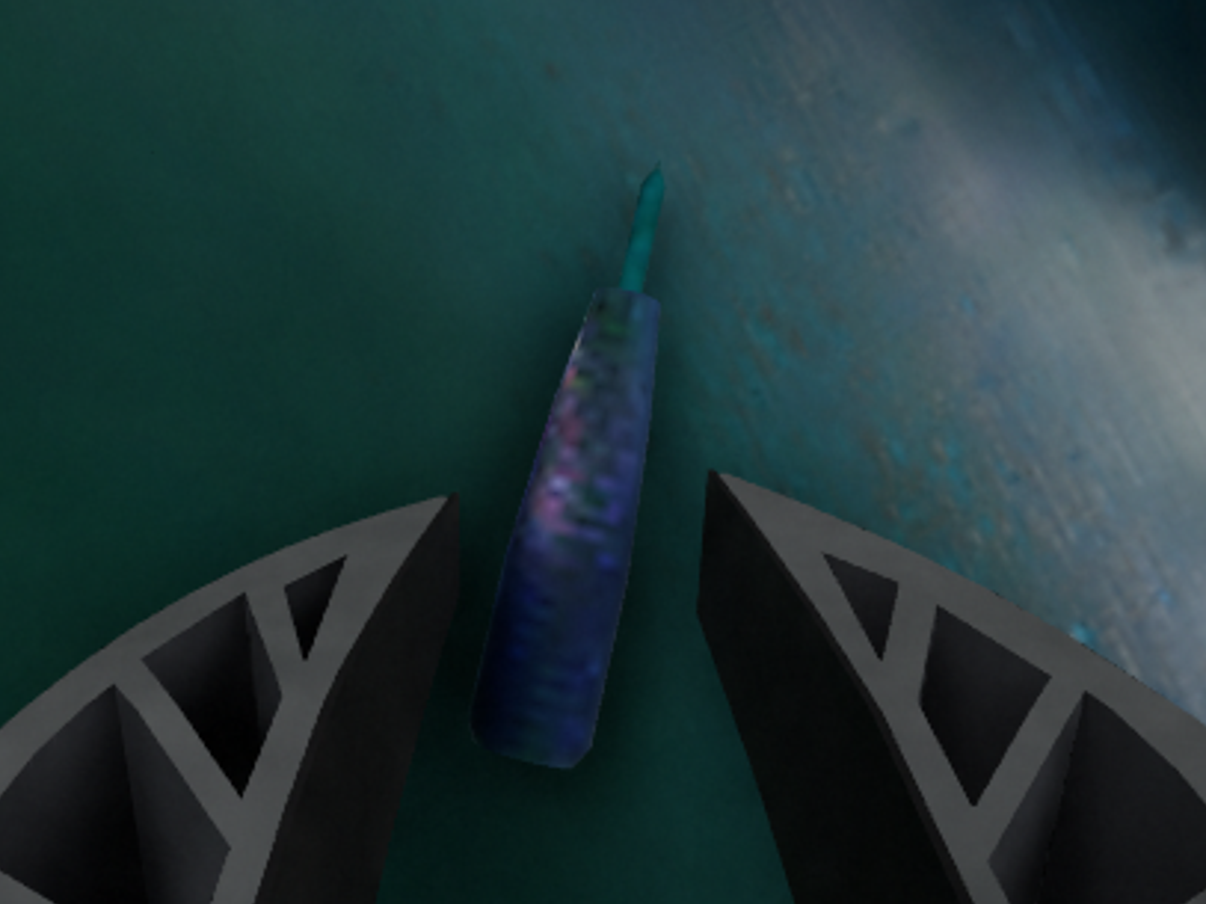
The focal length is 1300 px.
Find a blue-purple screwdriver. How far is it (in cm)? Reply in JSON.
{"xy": [576, 532], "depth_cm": 12.2}
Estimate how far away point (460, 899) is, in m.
0.131
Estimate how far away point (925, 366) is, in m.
0.136
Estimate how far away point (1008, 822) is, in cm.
7.1
